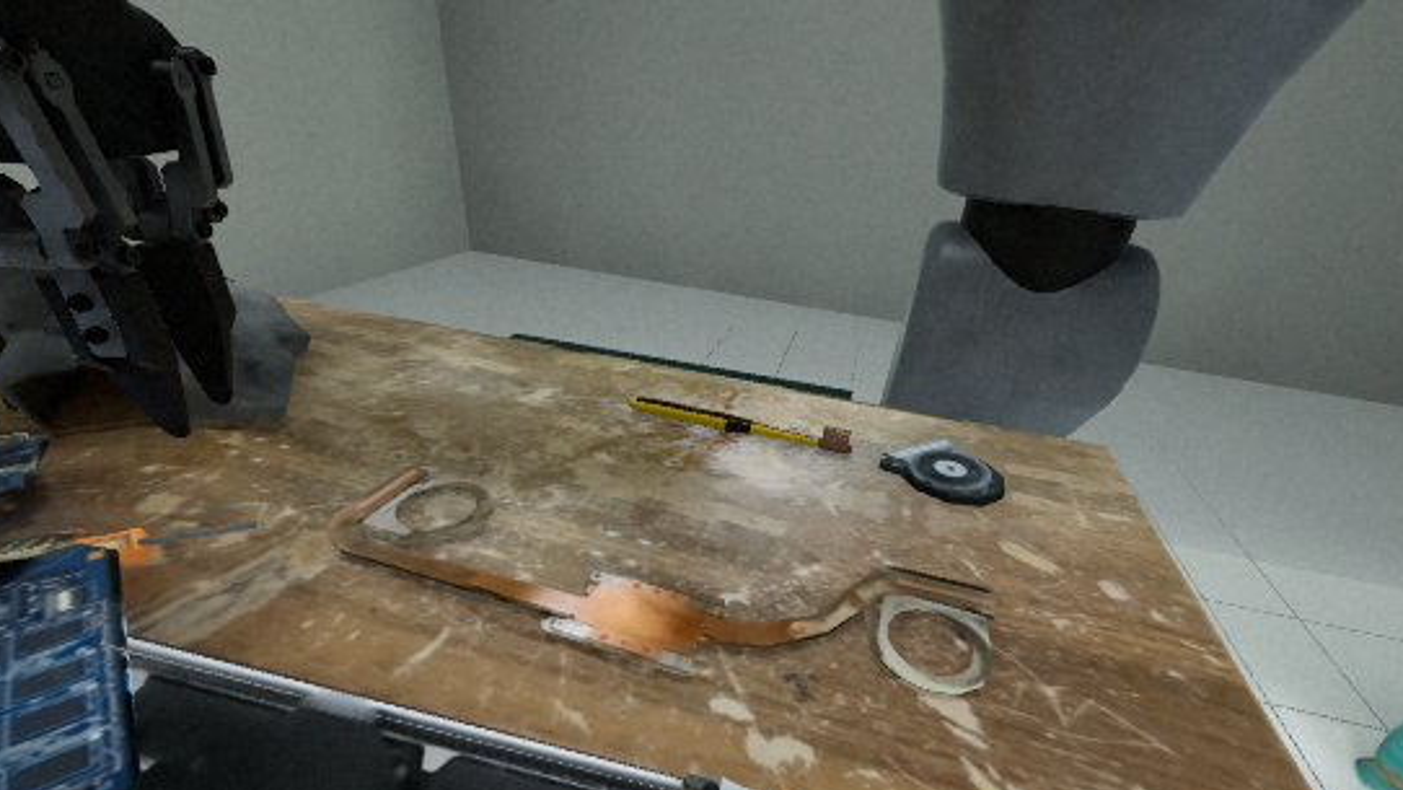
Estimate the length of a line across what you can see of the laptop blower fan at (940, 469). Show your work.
True size ≈ 5.6 cm
Endpoints: (905, 448), (992, 502)
Size in pixels = sqrt((992 - 905)^2 + (502 - 448)^2) = 102 px
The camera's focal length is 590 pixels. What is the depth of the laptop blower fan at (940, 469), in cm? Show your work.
Depth = focal length * true size / size in pixels = 590 * 5.6 / 102 = 32.4 cm
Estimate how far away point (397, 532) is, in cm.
25.2
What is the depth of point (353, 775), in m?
0.155
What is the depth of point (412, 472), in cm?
28.7
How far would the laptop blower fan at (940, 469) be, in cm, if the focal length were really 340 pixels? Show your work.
Depth = focal length * true size / size in pixels = 340 * 5.6 / 102 = 18.7 cm
